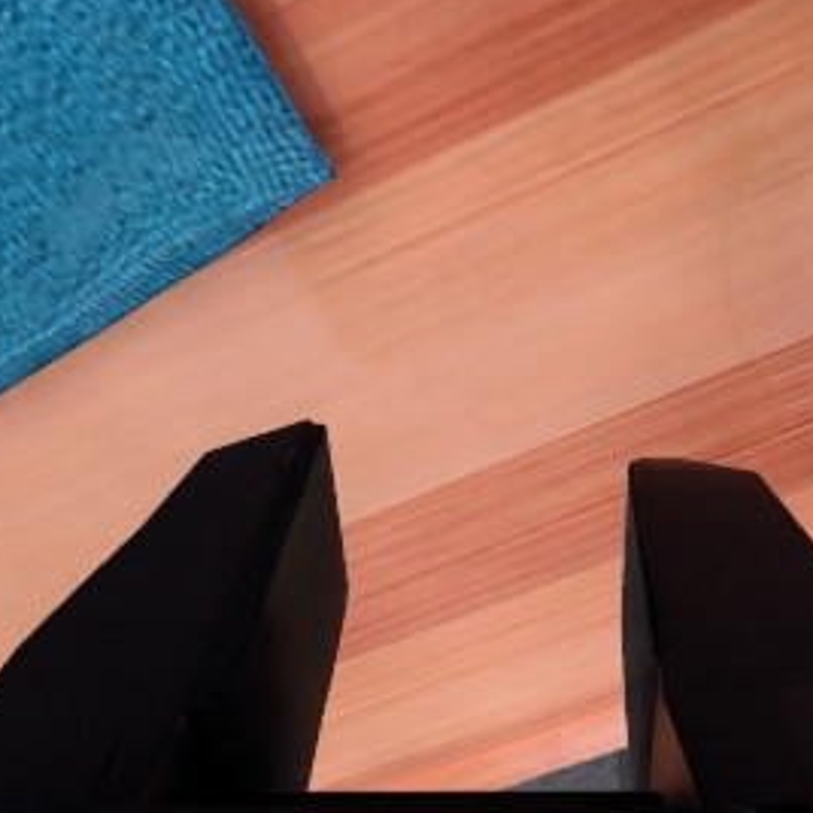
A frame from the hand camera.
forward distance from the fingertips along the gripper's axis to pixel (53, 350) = 8.4cm
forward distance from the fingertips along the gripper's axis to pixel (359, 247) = 8.9cm
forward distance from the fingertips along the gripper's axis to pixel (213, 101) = 8.0cm
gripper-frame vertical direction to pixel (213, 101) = Up
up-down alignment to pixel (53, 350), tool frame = 2.5cm down
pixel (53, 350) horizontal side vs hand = Left
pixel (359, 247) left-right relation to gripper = Left
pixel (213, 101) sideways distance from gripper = 4.6cm left
